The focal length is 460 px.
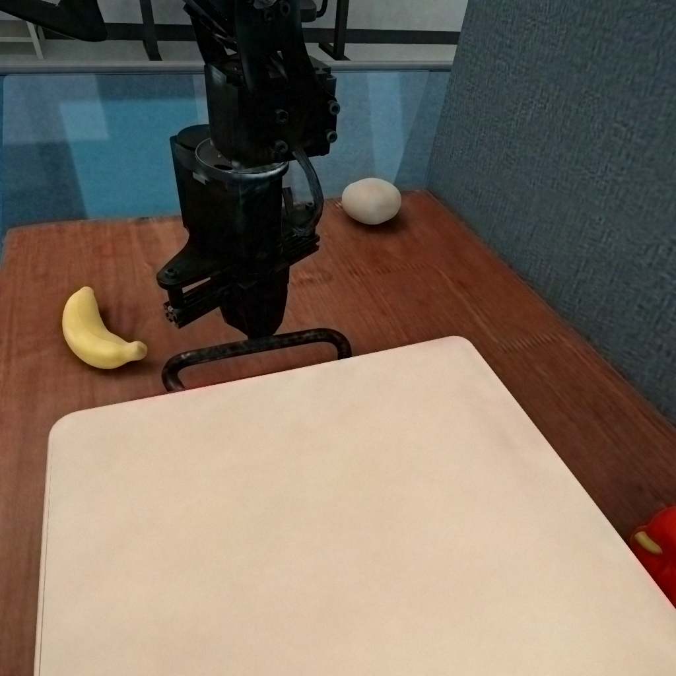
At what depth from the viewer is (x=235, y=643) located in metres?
0.106

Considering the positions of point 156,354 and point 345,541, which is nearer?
point 345,541

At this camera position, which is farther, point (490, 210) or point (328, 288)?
point (490, 210)

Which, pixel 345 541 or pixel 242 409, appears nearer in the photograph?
pixel 345 541

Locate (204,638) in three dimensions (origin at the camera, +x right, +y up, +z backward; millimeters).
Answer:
(-31, -69, -106)

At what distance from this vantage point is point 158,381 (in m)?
0.282

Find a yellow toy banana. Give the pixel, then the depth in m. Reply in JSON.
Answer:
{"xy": [76, 323], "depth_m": 0.279}

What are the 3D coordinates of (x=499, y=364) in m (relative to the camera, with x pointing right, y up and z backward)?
(0.113, -0.019, -0.322)

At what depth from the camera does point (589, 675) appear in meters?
0.108

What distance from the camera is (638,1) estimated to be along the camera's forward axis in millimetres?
269

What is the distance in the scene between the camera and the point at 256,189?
20.0 centimetres

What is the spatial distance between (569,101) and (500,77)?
7.7cm

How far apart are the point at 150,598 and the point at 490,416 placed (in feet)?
0.379

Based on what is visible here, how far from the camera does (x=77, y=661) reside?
10.0cm

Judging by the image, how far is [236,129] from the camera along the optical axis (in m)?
0.176

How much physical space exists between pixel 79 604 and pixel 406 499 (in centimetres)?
8.7

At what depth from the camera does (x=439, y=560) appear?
123 mm

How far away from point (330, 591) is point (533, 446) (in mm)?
81

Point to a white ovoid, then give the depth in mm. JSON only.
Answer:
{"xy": [385, 198], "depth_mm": 411}
